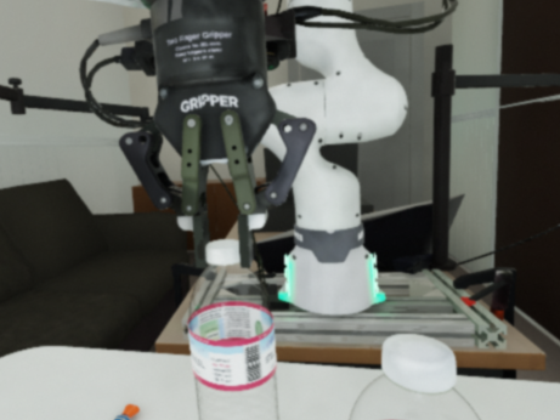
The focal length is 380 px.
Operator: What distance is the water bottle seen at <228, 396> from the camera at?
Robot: About 26 cm
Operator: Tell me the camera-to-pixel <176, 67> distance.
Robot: About 22 cm
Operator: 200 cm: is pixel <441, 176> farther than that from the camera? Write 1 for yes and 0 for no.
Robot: 0
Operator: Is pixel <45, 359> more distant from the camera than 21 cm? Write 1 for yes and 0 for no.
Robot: 1
